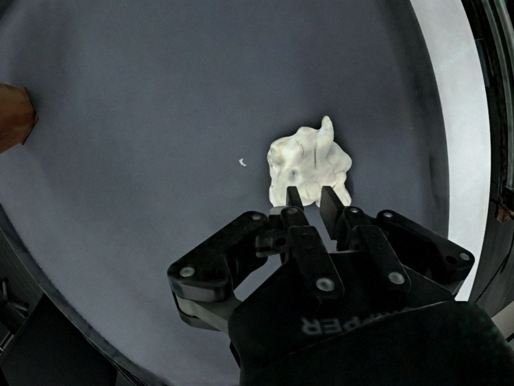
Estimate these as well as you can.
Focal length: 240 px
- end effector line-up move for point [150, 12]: left by 0.131 m, then up by 0.154 m
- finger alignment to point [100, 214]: left by 0.217 m, then down by 0.046 m
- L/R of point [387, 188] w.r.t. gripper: right
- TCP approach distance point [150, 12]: 0.049 m
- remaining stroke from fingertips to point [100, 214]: 0.050 m
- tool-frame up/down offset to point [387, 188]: down by 0.011 m
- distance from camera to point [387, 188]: 0.215 m
